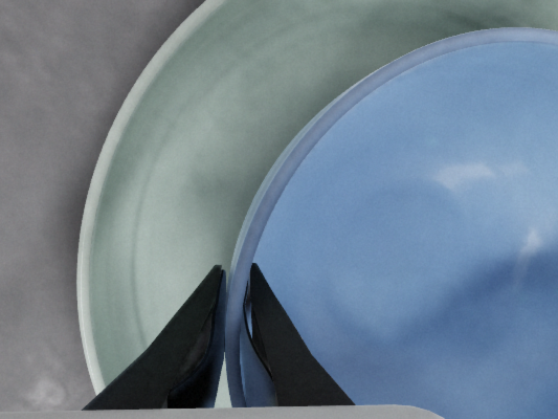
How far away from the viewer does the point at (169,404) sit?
0.102 m.
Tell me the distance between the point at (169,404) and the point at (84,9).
0.118 m.
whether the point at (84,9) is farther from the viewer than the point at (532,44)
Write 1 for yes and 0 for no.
1
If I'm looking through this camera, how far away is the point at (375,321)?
0.194 m.
